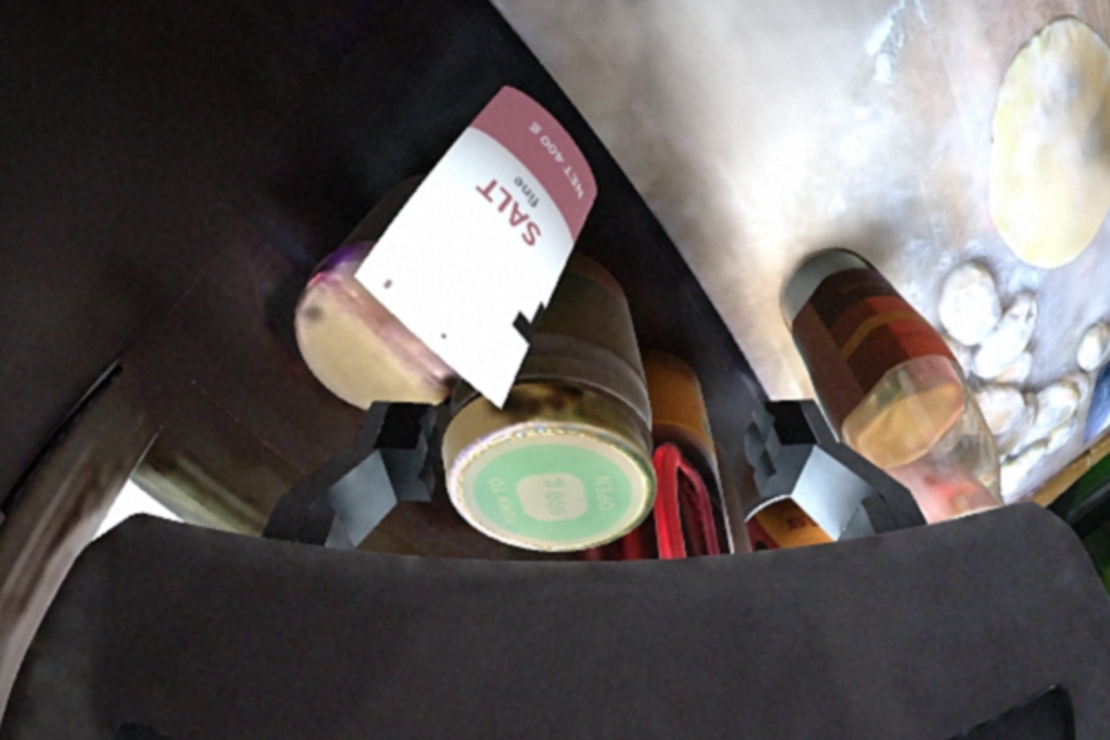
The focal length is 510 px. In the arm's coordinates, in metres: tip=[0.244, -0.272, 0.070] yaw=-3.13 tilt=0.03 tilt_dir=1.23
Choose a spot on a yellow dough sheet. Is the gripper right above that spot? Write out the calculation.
Yellow dough sheet: at (1054, 172)
Going straight down, the gripper lands at: (581, 195)
Gap right in the picture ≈ 0.341 m
Gap up in the picture ≈ 0.053 m
Picture right, in the arm's axes = (cos(yaw), sin(yaw)) = (cos(-3.13), sin(-3.13)) = (-1.000, -0.012)
Picture up, in the arm's axes = (-sin(yaw), cos(yaw)) = (0.012, -1.000)
Move = gap right × picture right + gap up × picture up = 0.341 × (-1.000, -0.012) + 0.053 × (0.012, -1.000) = (-0.340, -0.057) m
Goal = tip + move = (0.244, -0.272) + (-0.340, -0.057) = (-0.096, -0.329) m
Distance to move = √((-0.340)² + (-0.057)²) = 0.345 m
Lined up (within 0.02 m)? 0.345 ≥ 0.02, so no
